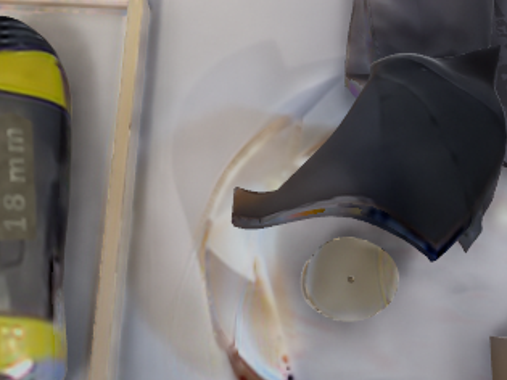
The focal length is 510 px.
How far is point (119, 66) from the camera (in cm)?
22.5
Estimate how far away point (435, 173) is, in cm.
14.8
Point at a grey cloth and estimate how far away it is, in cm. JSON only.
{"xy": [494, 52], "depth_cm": 20.0}
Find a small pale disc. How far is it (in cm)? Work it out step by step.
Position in the image: (333, 284)
Opposite edges: (307, 259), (390, 300)
Span in pixels = sqrt((390 - 307)^2 + (300 - 259)^2) = 93 px
Physical span: about 3.4 cm
Depth = focal length * physical span / span in pixels = 510 * 3.4 / 93 = 18.6 cm
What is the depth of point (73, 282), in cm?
19.8
